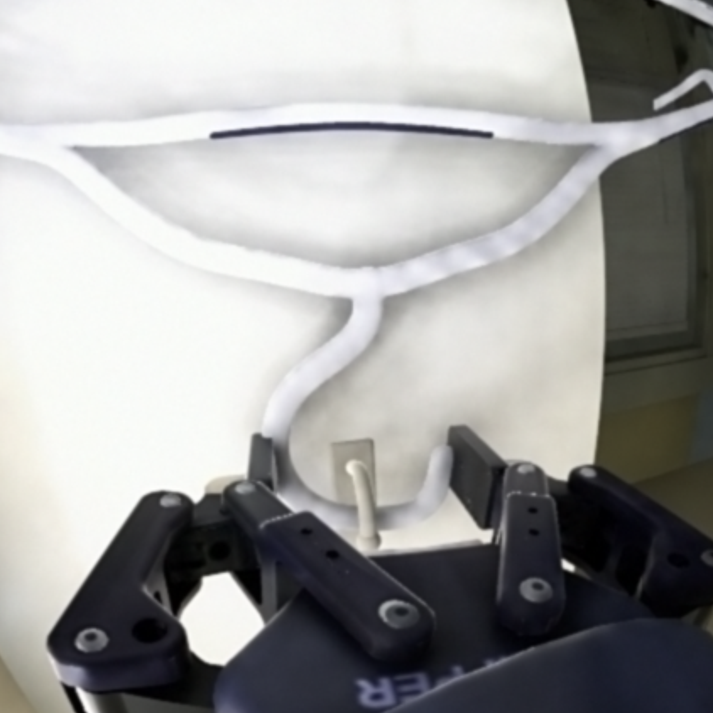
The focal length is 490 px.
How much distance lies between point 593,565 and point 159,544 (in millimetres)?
114

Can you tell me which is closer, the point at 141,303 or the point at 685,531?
the point at 685,531

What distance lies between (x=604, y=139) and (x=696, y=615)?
0.498 ft

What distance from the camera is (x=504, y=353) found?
0.614 feet

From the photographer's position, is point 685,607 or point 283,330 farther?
point 283,330

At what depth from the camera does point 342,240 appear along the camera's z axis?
0.547ft

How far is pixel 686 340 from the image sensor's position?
4.482 feet

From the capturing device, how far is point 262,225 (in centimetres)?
16.1

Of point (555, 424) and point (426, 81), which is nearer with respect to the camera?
point (426, 81)

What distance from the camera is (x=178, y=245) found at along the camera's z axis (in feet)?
0.435

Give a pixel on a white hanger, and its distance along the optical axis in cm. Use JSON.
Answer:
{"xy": [262, 120], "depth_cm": 12.9}

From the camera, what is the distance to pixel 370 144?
16.0 cm

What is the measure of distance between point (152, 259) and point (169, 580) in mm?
107

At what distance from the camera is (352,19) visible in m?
0.148

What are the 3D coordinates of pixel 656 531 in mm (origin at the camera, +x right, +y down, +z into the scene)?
(73, 40, 96)

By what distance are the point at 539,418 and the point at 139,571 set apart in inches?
6.61

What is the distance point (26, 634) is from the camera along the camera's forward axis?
7.28 inches

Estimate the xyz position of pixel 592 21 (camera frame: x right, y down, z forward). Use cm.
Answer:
(73.0, -96.2, 108.1)
